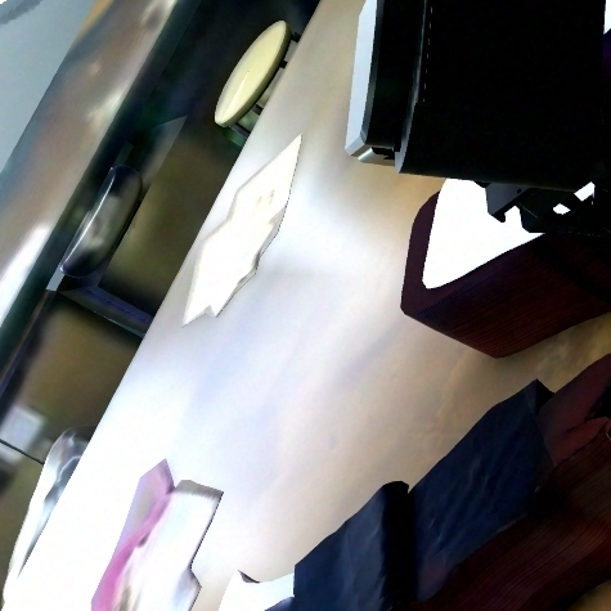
**Am I right that pixel (263, 189) is closer to the camera than pixel (606, 39), or not?**
nope

**Say the depth of the pink angular sheet at (161, 481). (in m) No need to be exact. Answer in a sentence.**
The distance between the lens and the pink angular sheet at (161, 481) is 1.9 metres.

**Say the depth of pixel (423, 3). (in m) No need to be exact. Answer in a sentence.**
The camera is separated from pixel (423, 3) by 0.6 metres.

**Which would the camera see as farther away: pixel (251, 230) or pixel (376, 520)? Answer in a sentence.**
In this photo, of pixel (251, 230) and pixel (376, 520), the more distant one is pixel (251, 230).

